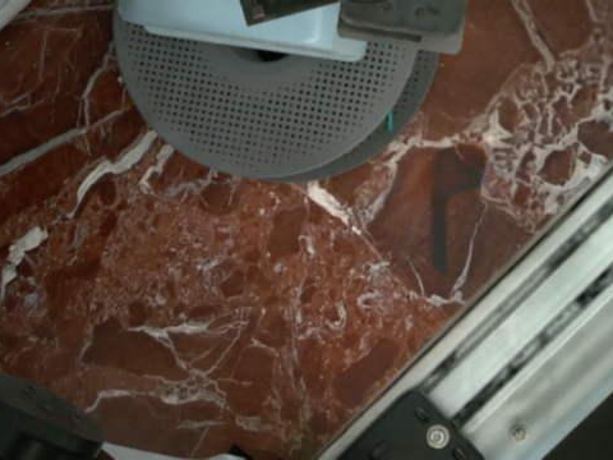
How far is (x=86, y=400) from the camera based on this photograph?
1.636 m

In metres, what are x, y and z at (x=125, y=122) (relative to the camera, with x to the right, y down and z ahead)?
(-0.119, -0.071, 1.635)

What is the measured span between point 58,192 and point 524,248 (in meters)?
0.315

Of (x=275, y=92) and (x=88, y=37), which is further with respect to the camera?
(x=88, y=37)

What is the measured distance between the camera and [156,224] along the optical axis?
162.7 centimetres

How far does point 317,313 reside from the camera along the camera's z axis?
1597 mm

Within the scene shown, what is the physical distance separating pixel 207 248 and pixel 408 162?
0.473 feet

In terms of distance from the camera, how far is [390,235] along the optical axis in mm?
1587

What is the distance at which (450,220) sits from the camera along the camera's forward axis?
1577mm

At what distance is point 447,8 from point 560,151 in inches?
10.58

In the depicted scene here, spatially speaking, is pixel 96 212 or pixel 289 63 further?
pixel 96 212

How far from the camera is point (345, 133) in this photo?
152.7cm

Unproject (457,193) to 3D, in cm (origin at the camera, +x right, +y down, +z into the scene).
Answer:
(9.6, -2.3, 157.6)

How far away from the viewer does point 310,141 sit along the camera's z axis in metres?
1.532

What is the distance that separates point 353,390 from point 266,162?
0.163m

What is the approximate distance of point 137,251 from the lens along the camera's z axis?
5.347 feet

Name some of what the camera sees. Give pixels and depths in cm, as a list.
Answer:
- grey round spool (187,65): 155.4 cm
